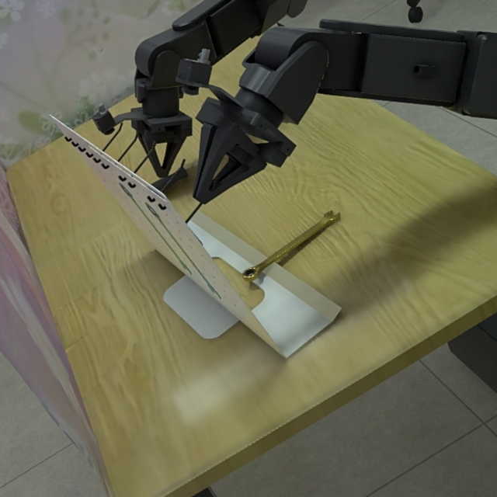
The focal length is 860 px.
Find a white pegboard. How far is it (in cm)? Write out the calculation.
Location: (299, 314)
Edges: (61, 122), (299, 348)
Span in pixels = sqrt((299 - 61)**2 + (348 - 122)**2) = 328 px
True span ~ 40.0 cm
Distance from the camera = focal length * true span / span in pixels = 860 * 40.0 / 328 = 104.9 cm
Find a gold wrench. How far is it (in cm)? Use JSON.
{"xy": [286, 248], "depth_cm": 111.0}
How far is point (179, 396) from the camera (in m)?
1.01
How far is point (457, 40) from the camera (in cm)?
89.8
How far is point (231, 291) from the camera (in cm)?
93.5
